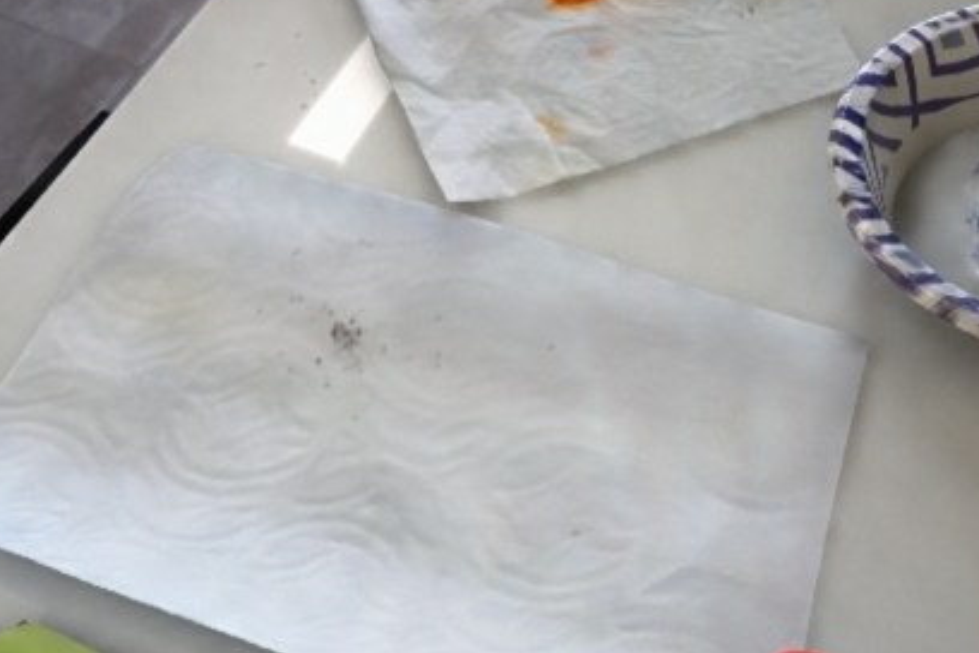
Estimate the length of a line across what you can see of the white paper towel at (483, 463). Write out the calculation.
Real size ≈ 26.4 cm
Edges: (54, 304), (815, 586)
Size in pixels = sqrt((815 - 54)^2 + (586 - 304)^2) = 812 px
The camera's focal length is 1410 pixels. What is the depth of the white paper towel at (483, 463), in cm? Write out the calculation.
Distance from the camera = focal length * real size / size in pixels = 1410 * 26.4 / 812 = 45.8 cm
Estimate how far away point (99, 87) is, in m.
1.732
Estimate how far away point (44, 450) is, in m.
0.441
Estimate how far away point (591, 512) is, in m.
0.428
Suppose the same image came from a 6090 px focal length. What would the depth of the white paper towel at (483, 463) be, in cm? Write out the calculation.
Distance from the camera = focal length * real size / size in pixels = 6090 * 26.4 / 812 = 198.0 cm
